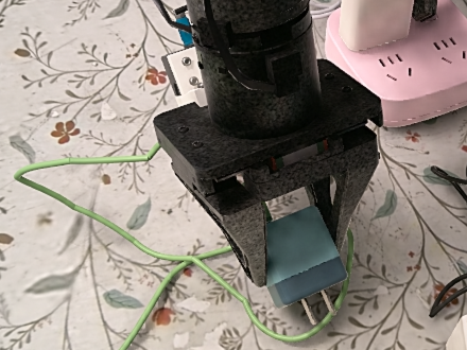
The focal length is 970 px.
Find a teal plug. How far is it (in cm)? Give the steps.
Location: (292, 268)
Opposite edges: (301, 209), (310, 321)
Apparent size = sqrt((310 - 301)^2 + (321 - 209)^2) = 112 px
Real size: about 6.3 cm
Distance = focal length * real size / apparent size = 970 * 6.3 / 112 = 54.6 cm
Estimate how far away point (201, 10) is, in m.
0.43
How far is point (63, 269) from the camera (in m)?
0.57
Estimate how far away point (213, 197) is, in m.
0.48
